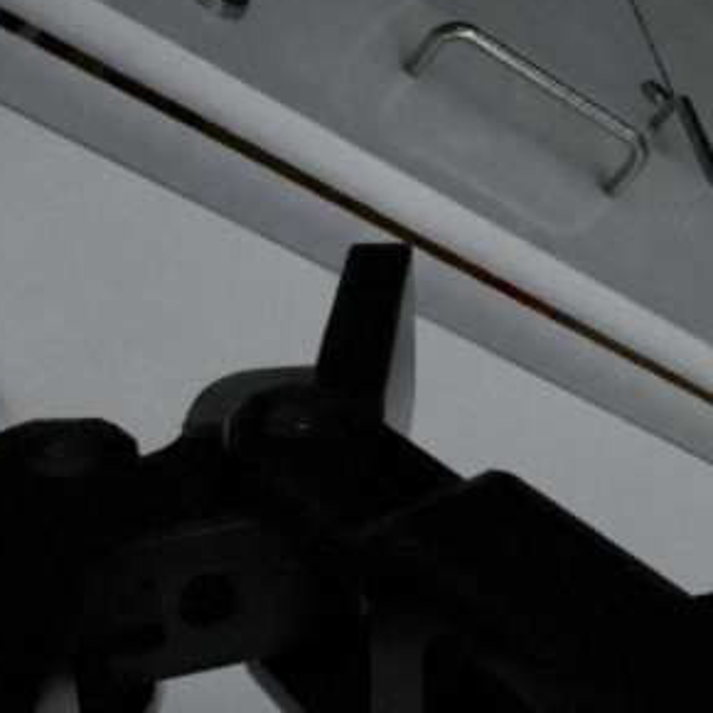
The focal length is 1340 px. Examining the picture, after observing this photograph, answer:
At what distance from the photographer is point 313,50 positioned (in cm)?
47.5

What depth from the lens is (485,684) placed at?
0.341ft

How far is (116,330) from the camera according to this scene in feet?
1.390

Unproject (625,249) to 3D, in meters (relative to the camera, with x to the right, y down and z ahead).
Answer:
(0.106, -0.042, 0.520)

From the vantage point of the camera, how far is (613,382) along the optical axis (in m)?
0.472

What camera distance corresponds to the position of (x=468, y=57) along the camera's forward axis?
22.14 inches

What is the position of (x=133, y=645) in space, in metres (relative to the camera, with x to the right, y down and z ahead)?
(-0.019, 0.024, 0.120)

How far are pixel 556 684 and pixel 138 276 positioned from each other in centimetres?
33.9

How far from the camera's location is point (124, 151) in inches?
15.34

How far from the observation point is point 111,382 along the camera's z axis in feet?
1.436

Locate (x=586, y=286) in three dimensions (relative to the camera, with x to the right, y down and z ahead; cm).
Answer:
(8.4, -2.6, 48.5)

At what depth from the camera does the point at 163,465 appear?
12.2 centimetres

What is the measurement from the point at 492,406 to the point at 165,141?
0.456ft

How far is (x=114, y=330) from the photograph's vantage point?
1.390ft
